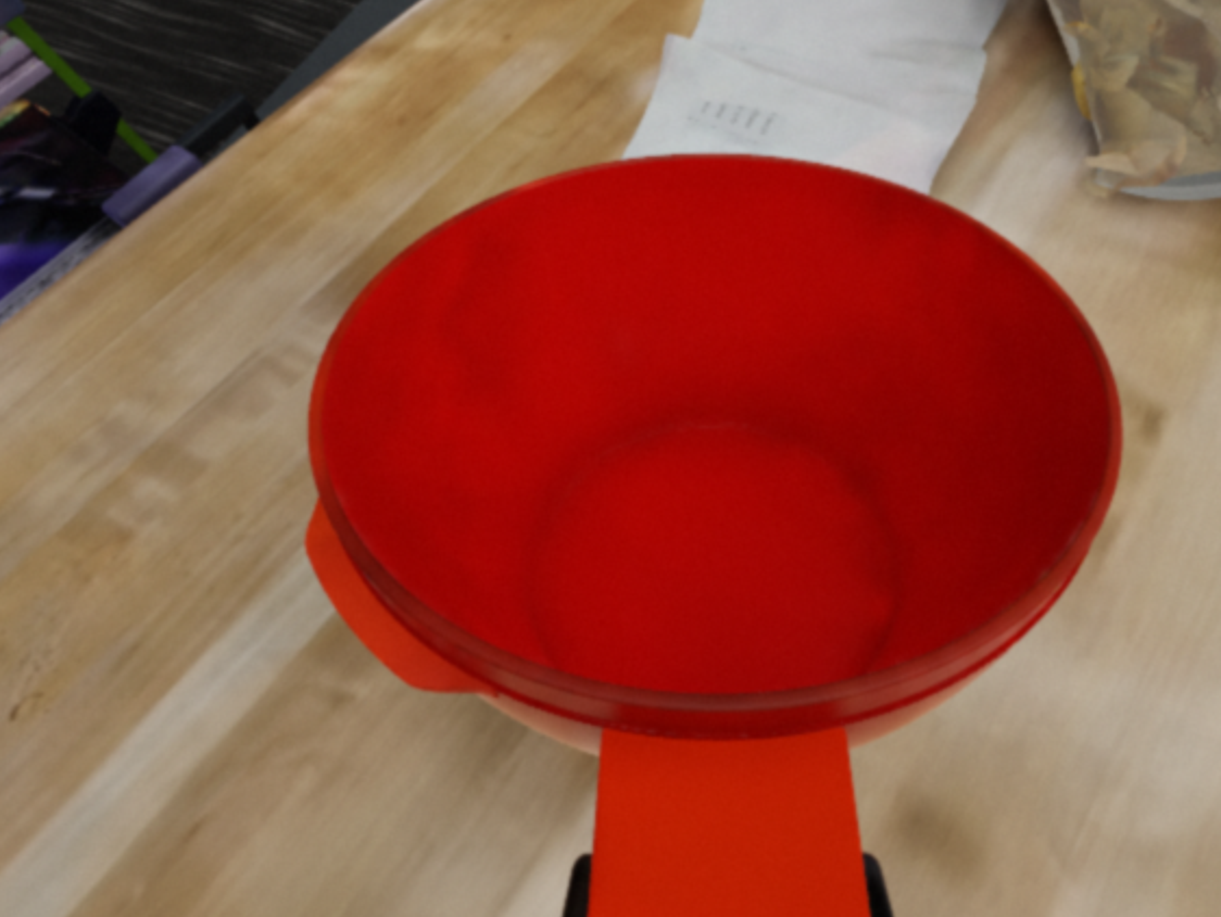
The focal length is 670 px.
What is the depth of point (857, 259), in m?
0.173
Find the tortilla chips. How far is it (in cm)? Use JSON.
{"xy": [1139, 157], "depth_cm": 27.8}
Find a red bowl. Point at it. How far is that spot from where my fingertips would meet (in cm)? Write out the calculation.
Where the fingertips would meet: pixel (725, 904), depth ≈ 10.0 cm
Red bowl: pixel (772, 381), depth ≈ 19.9 cm
Forward = object depth − fingertip depth = 19.9 − 10.0 = 9.9 cm
Right of the fingertips ≈ 1.6 cm
Down from the fingertips ≈ -8.5 cm
Distance = √(forward² + right² + down²) = √(9.9² + 1.6² + (-8.5)²) = 13.1 cm
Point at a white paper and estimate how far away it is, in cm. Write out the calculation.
Position in the image: (748, 116)
Opposite edges: (693, 104), (779, 132)
Size in the image = √((779 − 693)² + (132 − 104)²) = 90 px
Real size ≈ 4.4 cm
Distance = focal length × real size ÷ size in the image = 670 × 4.4 ÷ 90 = 32.8 cm
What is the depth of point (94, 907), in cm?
19.5
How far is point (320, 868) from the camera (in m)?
0.198
